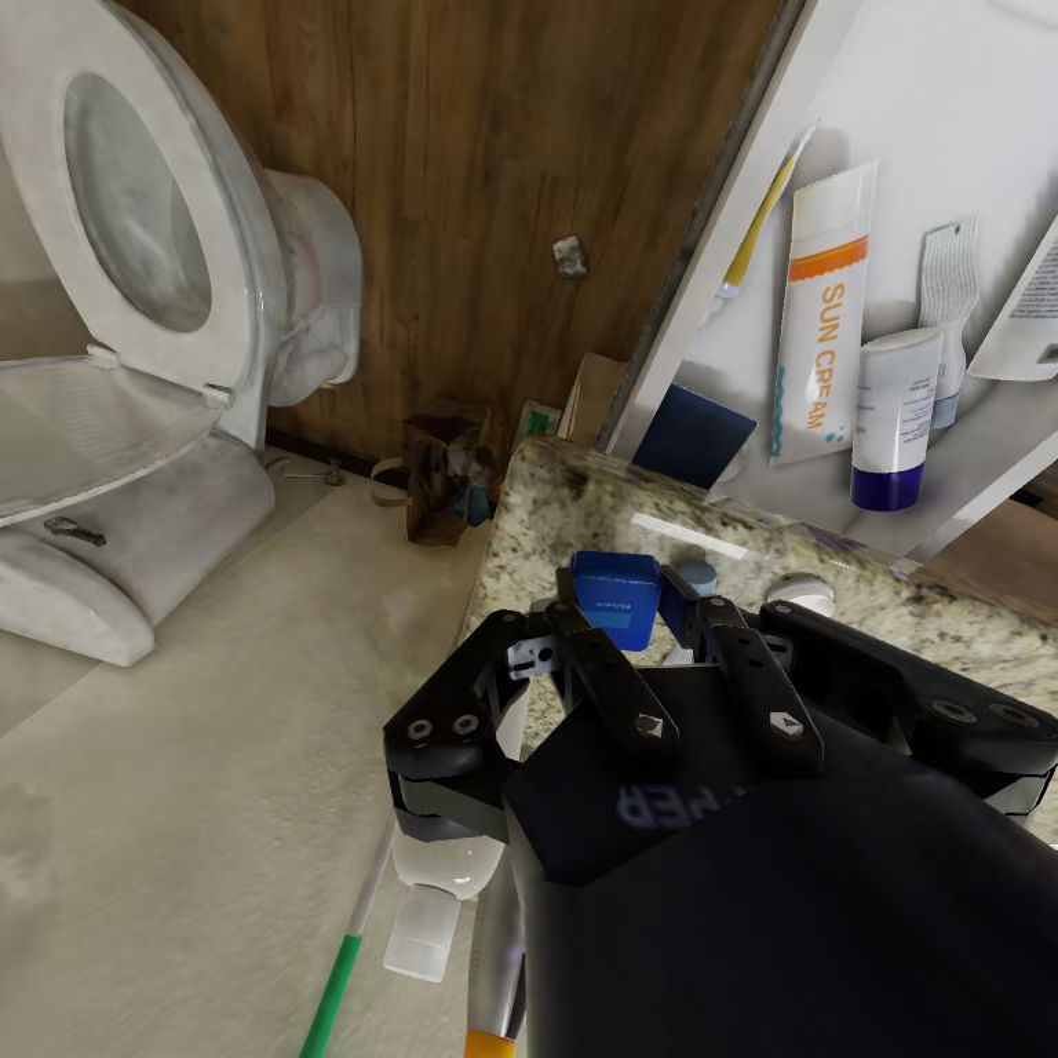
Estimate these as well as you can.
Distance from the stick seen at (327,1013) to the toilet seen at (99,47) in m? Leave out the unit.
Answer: 1.090
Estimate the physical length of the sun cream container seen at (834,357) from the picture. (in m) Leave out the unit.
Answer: 0.141
